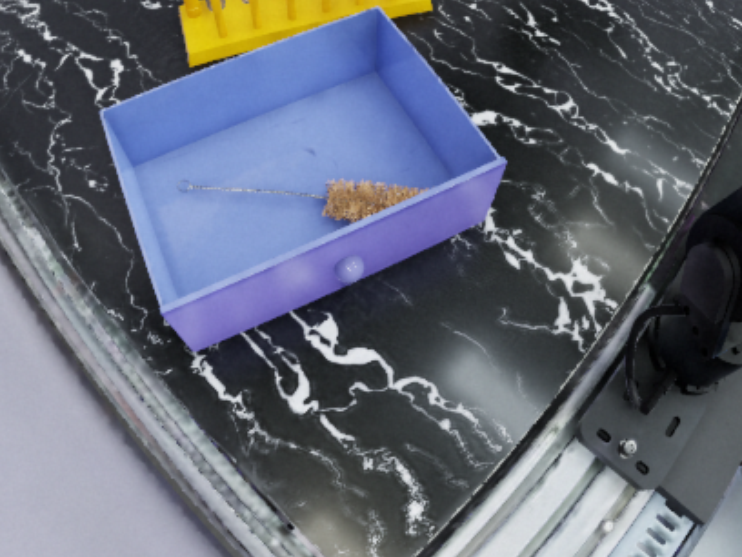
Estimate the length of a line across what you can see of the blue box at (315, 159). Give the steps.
Real span ≈ 23.5 cm
Edges: (136, 236), (456, 99)
Span in the image = √((456 − 136)² + (236 − 99)²) = 348 px
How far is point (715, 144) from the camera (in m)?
0.43
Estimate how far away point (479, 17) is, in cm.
52.2
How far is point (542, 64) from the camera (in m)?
0.49
